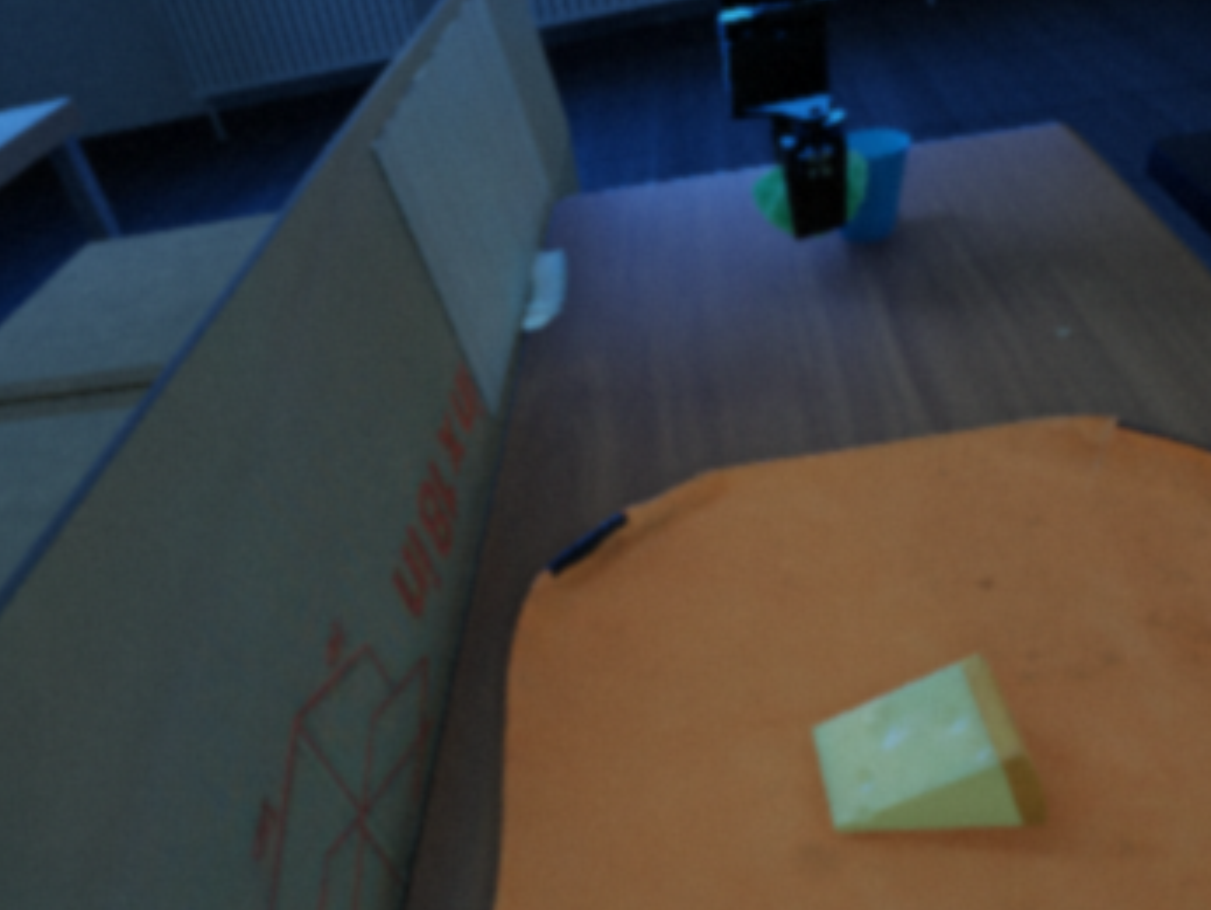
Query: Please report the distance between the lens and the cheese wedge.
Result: 10.9 in.
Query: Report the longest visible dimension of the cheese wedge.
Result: 2.2 in.
